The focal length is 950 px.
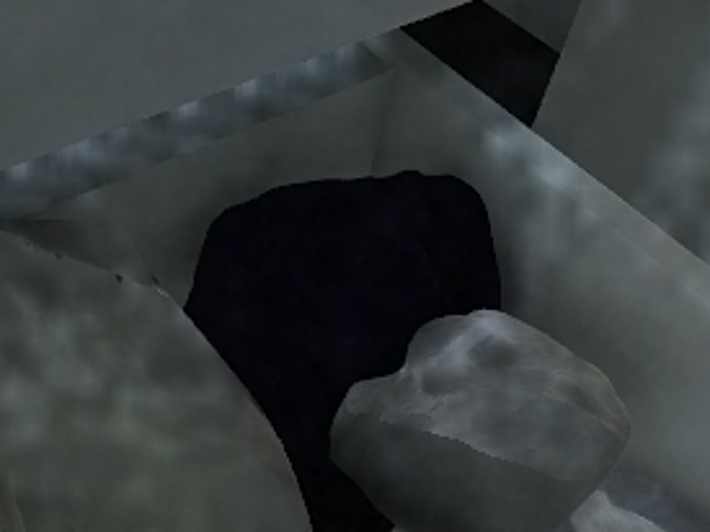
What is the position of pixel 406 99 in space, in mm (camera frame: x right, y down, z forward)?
(13, -43, 247)

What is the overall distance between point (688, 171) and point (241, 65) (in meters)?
0.207

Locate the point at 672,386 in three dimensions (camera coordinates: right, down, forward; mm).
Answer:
(72, 27, 217)

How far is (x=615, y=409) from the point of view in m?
0.203

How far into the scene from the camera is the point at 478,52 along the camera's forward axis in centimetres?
65.2

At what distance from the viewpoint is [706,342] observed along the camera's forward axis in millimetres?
205

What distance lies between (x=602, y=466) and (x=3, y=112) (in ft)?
0.404

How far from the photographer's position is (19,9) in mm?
124

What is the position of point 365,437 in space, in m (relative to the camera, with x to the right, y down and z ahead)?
(0.002, 0.035, 0.194)

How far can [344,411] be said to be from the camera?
0.200 metres

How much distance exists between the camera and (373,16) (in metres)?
0.175

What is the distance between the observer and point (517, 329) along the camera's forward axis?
226 millimetres

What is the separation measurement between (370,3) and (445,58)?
48.1 centimetres

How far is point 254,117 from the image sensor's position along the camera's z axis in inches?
8.78

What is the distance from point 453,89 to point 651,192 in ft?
0.413

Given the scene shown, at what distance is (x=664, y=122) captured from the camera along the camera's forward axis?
32.0cm

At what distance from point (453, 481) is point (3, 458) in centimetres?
8.6

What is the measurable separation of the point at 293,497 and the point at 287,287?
69mm
